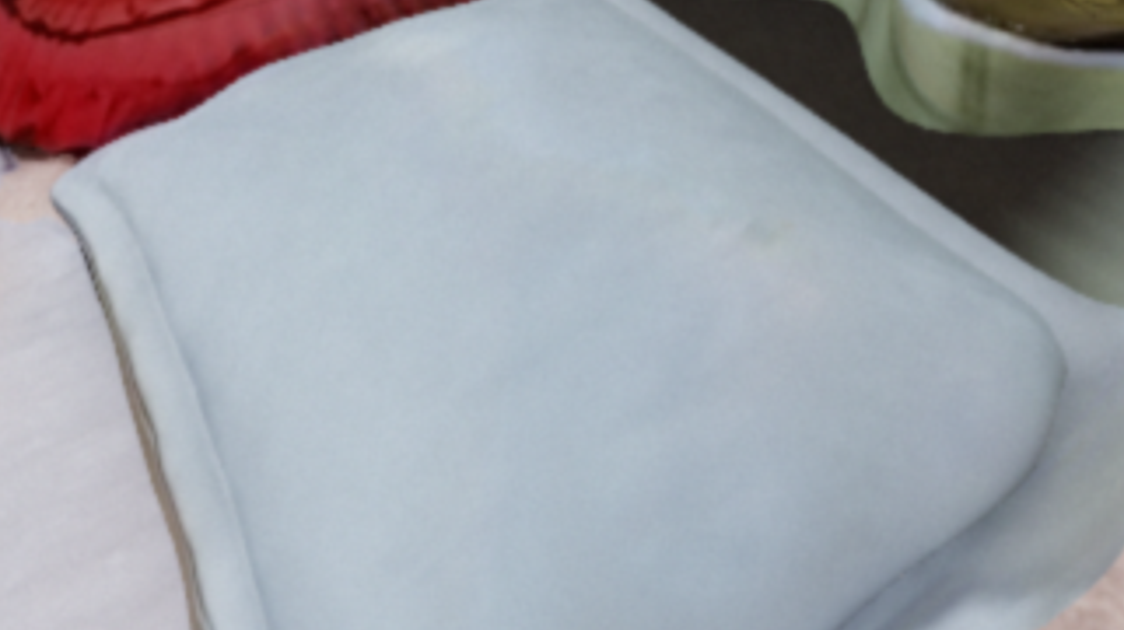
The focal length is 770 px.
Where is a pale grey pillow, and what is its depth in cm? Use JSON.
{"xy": [621, 295], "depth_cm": 26.3}
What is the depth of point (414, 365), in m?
0.250
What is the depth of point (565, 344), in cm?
25.0
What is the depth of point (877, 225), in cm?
29.7
